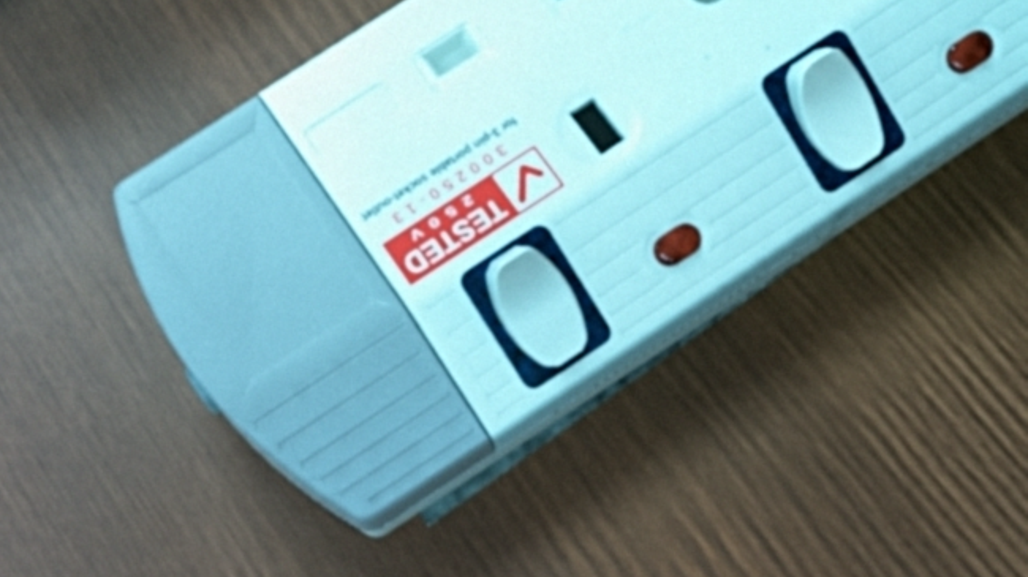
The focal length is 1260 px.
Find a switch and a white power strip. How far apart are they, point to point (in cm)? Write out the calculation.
Switch: pixel (527, 301), depth ~ 18.4 cm
White power strip: pixel (585, 117), depth ~ 19.0 cm
Gap in the image plane ~ 3.0 cm
Depth gap = 19.0 - 18.4 = 0.6 cm
Total distance = sqrt(gap in the image plane**2 + depth gap**2) = sqrt(3.0**2 + 0.6**2) = 3.1 cm
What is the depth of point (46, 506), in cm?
20.9
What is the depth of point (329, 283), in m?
0.186
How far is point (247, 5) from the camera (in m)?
0.228
